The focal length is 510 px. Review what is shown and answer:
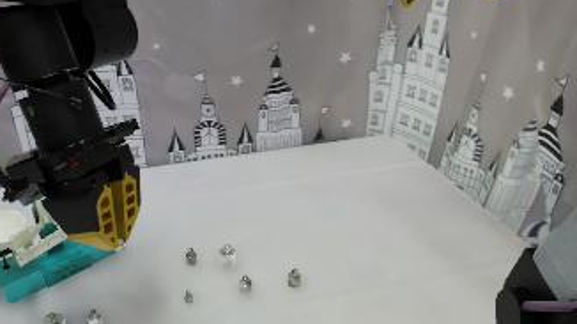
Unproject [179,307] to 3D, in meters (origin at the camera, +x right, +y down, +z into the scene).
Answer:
(-0.121, 0.162, 0.543)

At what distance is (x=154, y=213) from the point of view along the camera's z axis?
2.330 feet

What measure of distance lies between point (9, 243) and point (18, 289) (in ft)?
0.18

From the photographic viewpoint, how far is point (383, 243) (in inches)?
26.51

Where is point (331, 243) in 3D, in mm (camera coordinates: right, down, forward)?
(53, 107, 667)

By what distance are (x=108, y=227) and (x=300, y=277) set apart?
0.25m

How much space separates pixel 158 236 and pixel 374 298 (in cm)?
28.6

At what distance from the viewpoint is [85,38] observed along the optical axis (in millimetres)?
422

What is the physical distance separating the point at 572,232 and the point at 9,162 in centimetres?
43.4

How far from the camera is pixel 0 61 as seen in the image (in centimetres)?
37.5

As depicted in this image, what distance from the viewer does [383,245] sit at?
0.67 m

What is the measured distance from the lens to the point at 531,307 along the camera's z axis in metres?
0.39

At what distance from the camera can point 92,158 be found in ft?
1.26

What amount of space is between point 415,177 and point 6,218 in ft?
1.94

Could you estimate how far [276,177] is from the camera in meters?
0.82

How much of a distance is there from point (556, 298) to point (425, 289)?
22.6cm

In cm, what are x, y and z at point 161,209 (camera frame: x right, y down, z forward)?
(-18.4, 7.0, 71.9)

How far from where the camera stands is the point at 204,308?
0.54 meters
